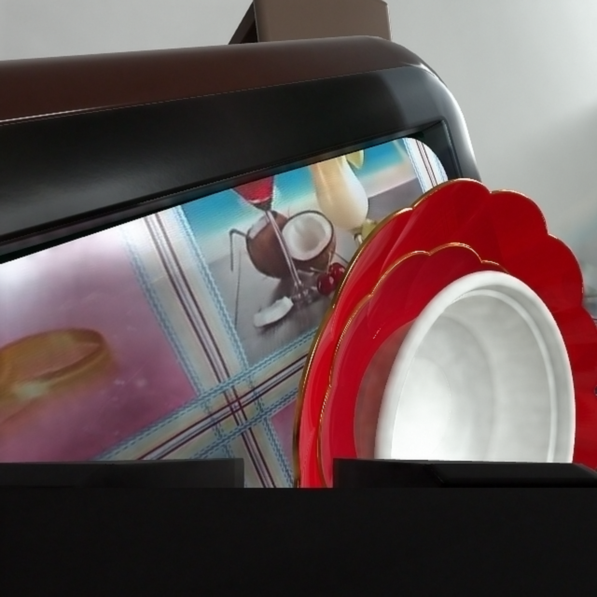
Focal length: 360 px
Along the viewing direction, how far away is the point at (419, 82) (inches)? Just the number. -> 7.6
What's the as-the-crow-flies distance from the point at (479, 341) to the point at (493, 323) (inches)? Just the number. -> 0.6
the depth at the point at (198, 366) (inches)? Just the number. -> 5.1
